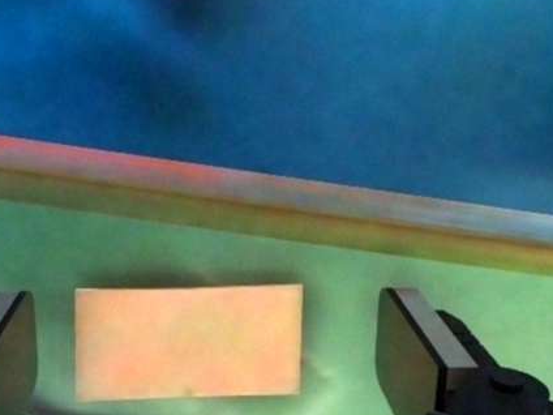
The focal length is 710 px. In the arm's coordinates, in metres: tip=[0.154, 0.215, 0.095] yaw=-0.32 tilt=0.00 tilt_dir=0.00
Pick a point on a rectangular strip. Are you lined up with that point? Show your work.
Rectangular strip: at (154, 338)
Spot straight below the gripper: (206, 313)
Gap right in the picture ≈ -0.012 m
Gap up in the picture ≈ -0.005 m
Picture right, in the arm's axes = (cos(yaw), sin(yaw)) = (cos(-0.32), sin(-0.32)) = (0.949, -0.315)
Picture up, in the arm's axes = (-sin(yaw), cos(yaw)) = (0.315, 0.949)
Move = gap right · picture right + gap up · picture up = -0.012 · (0.949, -0.315) + (-0.005) · (0.315, 0.949) = (-0.013, -0.001) m
Target = tip + move = (0.154, 0.215) + (-0.013, -0.001) = (0.141, 0.214) m
Distance to move = √((-0.013)² + (-0.001)²) = 0.013 m
Lined up (within 0.02 m)? 0.013 < 0.02, so yes
